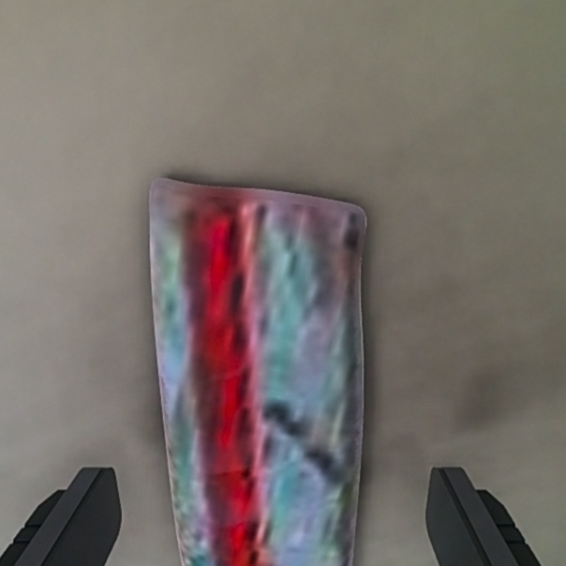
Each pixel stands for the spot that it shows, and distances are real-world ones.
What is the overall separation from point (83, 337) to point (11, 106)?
6.0 centimetres

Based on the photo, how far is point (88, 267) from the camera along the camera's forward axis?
11.2 centimetres

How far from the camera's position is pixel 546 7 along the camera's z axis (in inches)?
3.69

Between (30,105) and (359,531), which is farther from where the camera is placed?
(359,531)

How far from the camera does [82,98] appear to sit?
0.329 ft

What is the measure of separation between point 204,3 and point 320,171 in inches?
1.74

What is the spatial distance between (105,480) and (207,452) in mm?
27

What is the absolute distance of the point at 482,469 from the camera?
0.422 ft

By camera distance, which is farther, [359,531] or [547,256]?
[359,531]

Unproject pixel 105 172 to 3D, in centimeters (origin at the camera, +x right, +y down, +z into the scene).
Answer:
(-4.4, -2.7, 10.5)

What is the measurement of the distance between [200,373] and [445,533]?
0.235 feet

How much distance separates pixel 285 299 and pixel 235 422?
0.04 m

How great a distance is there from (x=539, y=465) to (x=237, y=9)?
6.06 inches

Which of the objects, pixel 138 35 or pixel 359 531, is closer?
pixel 138 35

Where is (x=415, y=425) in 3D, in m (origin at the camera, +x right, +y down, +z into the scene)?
(0.041, 0.044, 0.124)

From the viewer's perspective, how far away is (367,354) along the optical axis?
0.12 m

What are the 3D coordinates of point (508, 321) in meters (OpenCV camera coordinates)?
(0.063, 0.011, 0.114)

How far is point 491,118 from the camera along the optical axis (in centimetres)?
10.0

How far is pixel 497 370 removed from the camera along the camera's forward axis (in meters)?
0.12

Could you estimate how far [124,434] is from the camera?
12.6 centimetres

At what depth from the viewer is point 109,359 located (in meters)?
0.12
